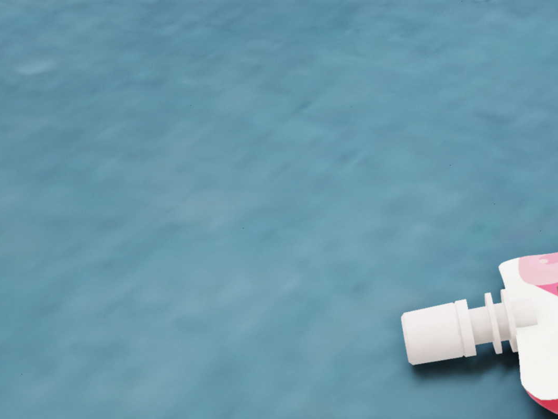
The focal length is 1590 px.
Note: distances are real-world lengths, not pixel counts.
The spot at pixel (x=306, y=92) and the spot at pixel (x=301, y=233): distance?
0.089 metres
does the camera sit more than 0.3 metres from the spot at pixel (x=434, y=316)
yes
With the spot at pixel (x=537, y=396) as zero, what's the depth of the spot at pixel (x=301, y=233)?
0.102 metres
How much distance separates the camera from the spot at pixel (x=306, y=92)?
0.572 metres
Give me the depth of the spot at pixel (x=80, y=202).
0.531 metres
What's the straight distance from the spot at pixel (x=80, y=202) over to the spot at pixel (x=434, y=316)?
0.154 metres
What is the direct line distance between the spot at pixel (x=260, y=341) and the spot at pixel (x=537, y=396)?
0.092 metres
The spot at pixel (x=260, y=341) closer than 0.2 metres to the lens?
no
